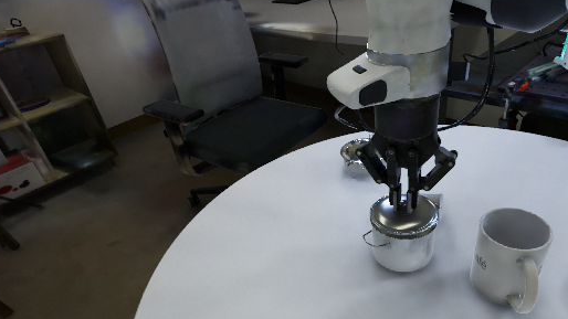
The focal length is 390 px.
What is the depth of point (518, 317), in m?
0.49
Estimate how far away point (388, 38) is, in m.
0.39
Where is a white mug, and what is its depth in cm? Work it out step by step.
Pixel: (514, 262)
Edges: (496, 302), (521, 209)
Apparent size = √((521 − 496)² + (302 − 209)²) = 96 px
Physical size ≈ 12.3 cm
Depth = focal length × physical size ÷ apparent size = 390 × 12.3 ÷ 96 = 50.0 cm
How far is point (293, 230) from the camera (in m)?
0.66
